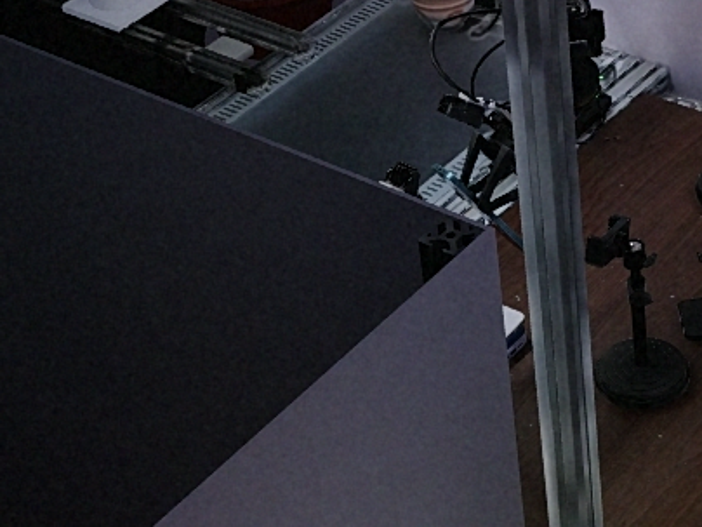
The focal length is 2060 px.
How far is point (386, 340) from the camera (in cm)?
121.0
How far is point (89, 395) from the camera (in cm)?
170.1
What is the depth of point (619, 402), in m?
2.41
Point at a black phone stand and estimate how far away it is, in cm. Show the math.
Pixel: (633, 360)
Edge pixels: (628, 217), (645, 408)
Size in the image = √((645 - 628)² + (408 - 217)²) = 192 px
Physical size ≈ 22.6 cm
Distance from the camera = focal length · physical size / size in the image = 2060 · 22.6 / 192 = 242.5 cm
